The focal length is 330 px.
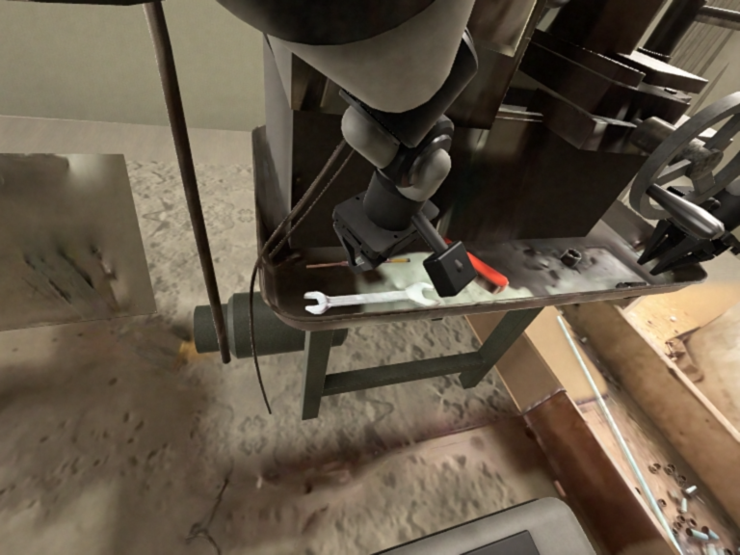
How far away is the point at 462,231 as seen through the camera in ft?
1.824

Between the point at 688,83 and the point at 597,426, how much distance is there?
1028 mm

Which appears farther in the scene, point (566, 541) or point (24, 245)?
point (24, 245)

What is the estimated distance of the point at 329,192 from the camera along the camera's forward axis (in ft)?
1.424

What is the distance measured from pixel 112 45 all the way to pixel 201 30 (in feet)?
1.369

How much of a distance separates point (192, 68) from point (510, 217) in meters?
1.905

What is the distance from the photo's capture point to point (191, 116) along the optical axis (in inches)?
74.03

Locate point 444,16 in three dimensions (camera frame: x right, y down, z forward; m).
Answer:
(0.015, -0.053, 0.068)

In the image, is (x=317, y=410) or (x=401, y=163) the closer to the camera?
(x=401, y=163)

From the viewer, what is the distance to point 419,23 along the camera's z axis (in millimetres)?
64

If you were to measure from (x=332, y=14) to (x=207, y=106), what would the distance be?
222.6 centimetres

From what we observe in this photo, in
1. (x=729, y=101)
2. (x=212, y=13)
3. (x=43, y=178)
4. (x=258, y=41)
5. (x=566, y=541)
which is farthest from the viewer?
(x=258, y=41)

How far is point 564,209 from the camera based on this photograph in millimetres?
584

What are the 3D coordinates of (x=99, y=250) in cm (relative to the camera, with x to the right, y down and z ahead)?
(-77.6, -7.9, 96.1)

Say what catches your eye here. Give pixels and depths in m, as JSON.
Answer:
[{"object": "grey handwheel", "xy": [685, 209], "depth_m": 0.315}, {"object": "silver open ended spanner", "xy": [324, 300], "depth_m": 0.425}]

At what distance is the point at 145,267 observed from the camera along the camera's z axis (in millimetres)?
1013

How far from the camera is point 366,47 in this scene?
67 mm

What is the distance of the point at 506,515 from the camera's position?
67.7 cm
